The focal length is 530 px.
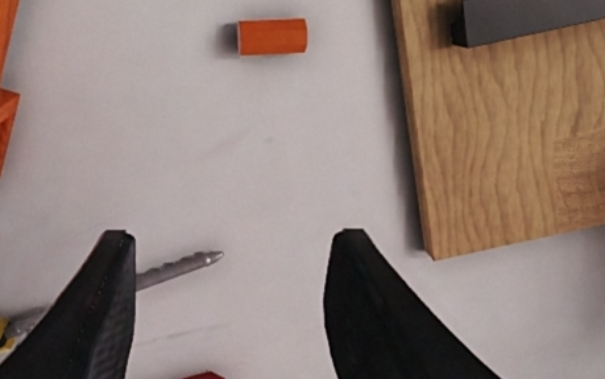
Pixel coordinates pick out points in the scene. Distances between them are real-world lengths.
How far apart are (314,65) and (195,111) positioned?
0.046 meters

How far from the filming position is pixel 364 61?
19.1 centimetres

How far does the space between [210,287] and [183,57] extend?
0.091 m

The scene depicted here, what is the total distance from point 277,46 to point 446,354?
4.62 inches

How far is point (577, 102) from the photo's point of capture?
0.203 m

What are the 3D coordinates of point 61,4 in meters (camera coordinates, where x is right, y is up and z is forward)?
(-0.082, 0.062, 0.162)

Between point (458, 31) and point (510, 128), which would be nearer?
point (458, 31)

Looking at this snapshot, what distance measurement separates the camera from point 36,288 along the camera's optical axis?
199 millimetres

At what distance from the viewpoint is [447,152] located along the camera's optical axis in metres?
0.200

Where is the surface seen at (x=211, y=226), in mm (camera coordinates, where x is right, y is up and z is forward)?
(-36, -13, 204)

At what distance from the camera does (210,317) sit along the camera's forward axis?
0.218m

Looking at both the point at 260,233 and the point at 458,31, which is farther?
the point at 260,233

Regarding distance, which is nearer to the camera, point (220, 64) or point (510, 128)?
point (220, 64)

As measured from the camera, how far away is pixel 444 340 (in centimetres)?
8.3

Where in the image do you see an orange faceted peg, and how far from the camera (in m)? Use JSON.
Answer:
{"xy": [256, 33], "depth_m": 0.168}

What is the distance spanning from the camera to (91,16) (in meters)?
0.165

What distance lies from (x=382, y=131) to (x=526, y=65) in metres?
0.053

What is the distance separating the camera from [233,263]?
8.32 inches
